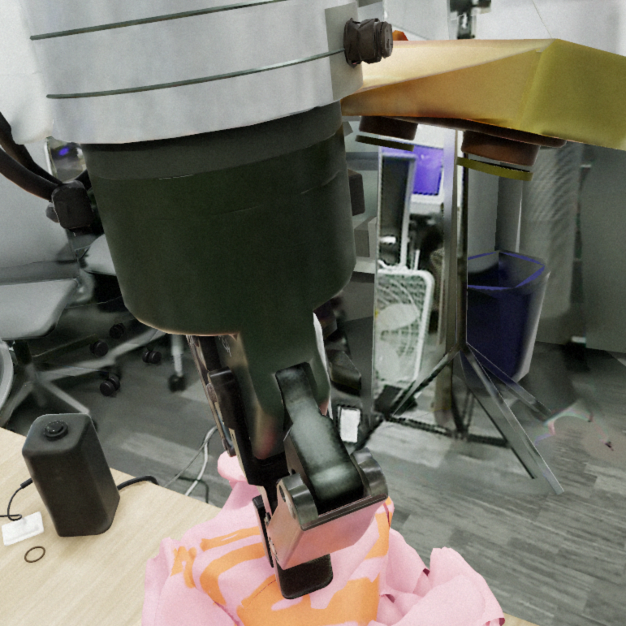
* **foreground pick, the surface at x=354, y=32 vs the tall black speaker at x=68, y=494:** The surface at x=354, y=32
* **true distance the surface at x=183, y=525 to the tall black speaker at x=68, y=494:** 17 cm
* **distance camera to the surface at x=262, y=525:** 25 cm
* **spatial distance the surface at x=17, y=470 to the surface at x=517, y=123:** 115 cm
